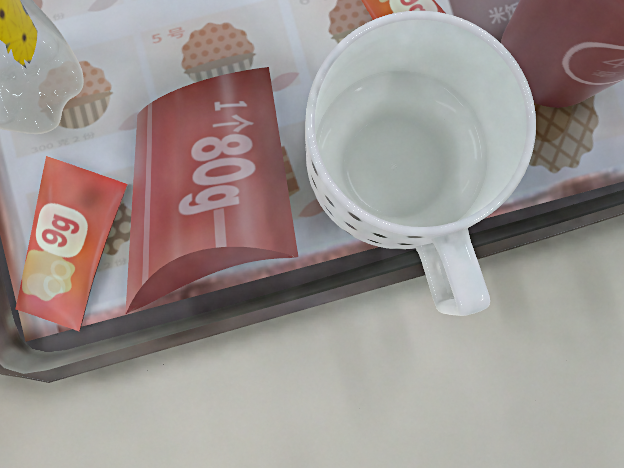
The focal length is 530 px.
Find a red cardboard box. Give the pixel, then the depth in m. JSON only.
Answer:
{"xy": [179, 203], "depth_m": 0.242}

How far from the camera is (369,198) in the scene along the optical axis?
0.925 feet

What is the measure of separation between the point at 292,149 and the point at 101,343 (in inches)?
5.75

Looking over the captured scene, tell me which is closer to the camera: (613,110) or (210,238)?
(210,238)

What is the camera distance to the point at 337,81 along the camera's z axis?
243mm

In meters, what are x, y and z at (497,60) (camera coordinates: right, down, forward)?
(0.075, -0.070, 0.217)

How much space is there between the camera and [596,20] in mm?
204

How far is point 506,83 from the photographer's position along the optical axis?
0.725 ft

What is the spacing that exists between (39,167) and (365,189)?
0.586 feet

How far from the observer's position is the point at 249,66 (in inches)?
11.68

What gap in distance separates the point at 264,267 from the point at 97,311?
92 millimetres

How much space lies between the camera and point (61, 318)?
0.281 metres

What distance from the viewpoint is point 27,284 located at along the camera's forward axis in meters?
0.282

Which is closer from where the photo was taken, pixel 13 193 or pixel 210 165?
pixel 210 165

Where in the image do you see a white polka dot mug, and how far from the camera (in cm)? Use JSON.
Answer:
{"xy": [378, 167], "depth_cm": 28.4}

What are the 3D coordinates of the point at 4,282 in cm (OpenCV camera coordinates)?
(-16.6, 2.6, 28.8)

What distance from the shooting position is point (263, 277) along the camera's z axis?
28.5 centimetres

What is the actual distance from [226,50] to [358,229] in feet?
0.453

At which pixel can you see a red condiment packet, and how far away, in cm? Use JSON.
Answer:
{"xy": [70, 192], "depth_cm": 28.3}

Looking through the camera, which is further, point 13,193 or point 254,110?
point 13,193
